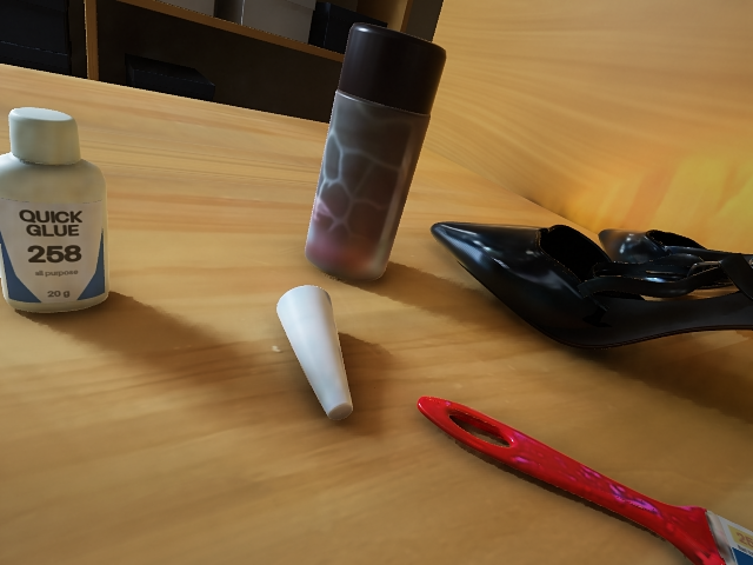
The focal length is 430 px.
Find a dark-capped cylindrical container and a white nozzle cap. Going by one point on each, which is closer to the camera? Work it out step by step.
Dark-capped cylindrical container: pixel (379, 146), depth ≈ 20.4 cm
White nozzle cap: pixel (312, 304), depth ≈ 17.2 cm
Comparison: 17.2 < 20.4
Closer: white nozzle cap
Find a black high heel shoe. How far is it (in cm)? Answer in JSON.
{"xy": [554, 279], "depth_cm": 23.5}
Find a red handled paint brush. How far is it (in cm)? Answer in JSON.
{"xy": [726, 539], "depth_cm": 13.3}
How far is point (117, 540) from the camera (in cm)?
9.8
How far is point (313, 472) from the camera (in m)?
0.127
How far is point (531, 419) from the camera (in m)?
0.174
